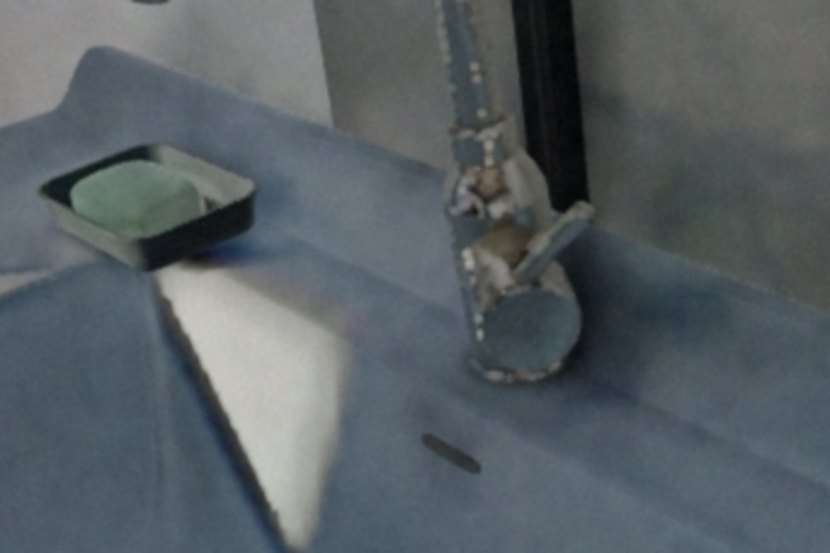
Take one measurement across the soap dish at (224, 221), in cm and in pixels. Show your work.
True size ≈ 9.5 cm
Edge pixels: (77, 235), (235, 172)
Size in pixels = √((235 − 77)² + (235 − 172)²) = 170 px
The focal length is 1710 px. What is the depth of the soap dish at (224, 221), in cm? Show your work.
Depth = focal length × true size ÷ size in pixels = 1710 × 9.5 ÷ 170 = 95.6 cm
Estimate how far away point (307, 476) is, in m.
0.856
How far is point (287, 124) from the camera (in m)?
0.972
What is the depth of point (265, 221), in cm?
96.8
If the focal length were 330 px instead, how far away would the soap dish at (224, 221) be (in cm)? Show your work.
Depth = focal length × true size ÷ size in pixels = 330 × 9.5 ÷ 170 = 18.4 cm
